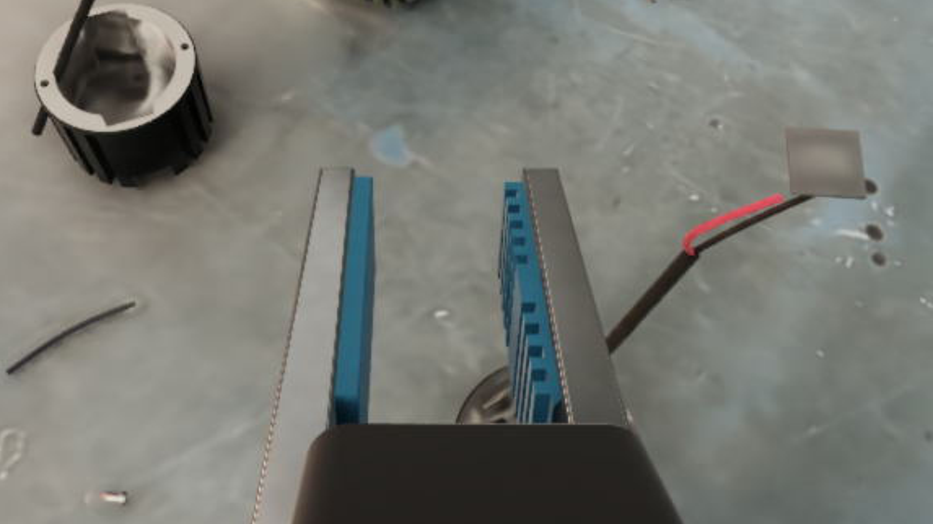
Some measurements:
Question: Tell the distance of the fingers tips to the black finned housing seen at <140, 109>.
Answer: About 0.175 m from the black finned housing seen at <140, 109>.

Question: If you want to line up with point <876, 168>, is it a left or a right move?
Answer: It's right for point <876, 168>.

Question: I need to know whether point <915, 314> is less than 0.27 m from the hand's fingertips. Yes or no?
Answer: Yes.

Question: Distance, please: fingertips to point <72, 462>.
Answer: The gap is 0.165 m.

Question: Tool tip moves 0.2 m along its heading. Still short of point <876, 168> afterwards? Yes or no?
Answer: No.

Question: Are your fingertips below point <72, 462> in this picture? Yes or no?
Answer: No.

